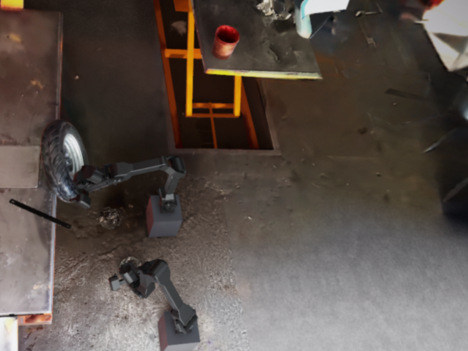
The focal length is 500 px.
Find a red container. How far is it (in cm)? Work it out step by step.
Position in the image: (220, 43)
Edges: (219, 59), (230, 26)
Size in the image = sqrt((230 - 219)^2 + (59 - 26)^2) = 35 px
True size: about 15.5 cm
Distance = focal length * true size / size in the image = 500 * 15.5 / 35 = 221.4 cm
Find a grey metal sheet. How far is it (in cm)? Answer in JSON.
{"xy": [10, 160], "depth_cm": 238.2}
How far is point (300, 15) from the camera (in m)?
1.956
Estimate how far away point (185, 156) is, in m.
2.829
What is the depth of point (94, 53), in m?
3.099
